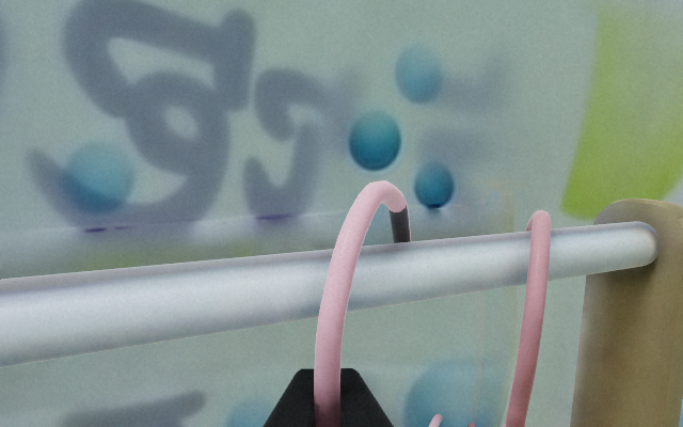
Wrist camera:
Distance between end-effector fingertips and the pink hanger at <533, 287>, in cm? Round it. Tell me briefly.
Around 5 centimetres to the pink hanger at <533, 287>.
